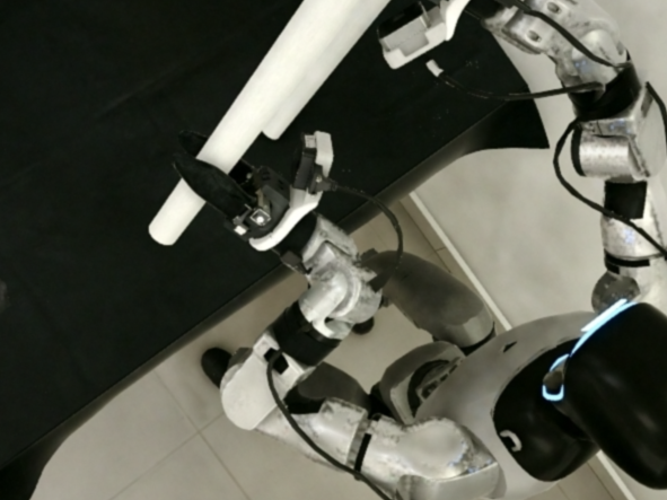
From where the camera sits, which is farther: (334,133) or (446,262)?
(446,262)

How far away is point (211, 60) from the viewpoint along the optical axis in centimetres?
107.9

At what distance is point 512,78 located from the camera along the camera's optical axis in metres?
1.178

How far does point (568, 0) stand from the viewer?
1.992 feet

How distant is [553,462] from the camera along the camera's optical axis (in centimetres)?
73.8

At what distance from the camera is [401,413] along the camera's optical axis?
43.11 inches

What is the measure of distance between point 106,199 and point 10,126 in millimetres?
150

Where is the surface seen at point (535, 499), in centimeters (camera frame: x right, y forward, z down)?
(48.9, 189.8, 60.4)

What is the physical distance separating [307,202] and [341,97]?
43.8 cm

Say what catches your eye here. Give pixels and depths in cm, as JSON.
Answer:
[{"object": "white table leg", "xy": [316, 8], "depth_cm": 61.4}]

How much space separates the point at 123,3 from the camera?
3.480ft

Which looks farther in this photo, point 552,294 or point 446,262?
point 446,262

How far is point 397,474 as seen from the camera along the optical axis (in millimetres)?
735

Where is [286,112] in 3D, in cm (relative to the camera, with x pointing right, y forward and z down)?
(-6.3, 104.2, -18.3)

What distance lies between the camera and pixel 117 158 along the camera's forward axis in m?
1.036

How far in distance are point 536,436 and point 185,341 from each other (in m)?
0.513

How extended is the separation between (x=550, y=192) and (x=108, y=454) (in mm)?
1080

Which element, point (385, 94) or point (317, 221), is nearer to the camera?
point (317, 221)
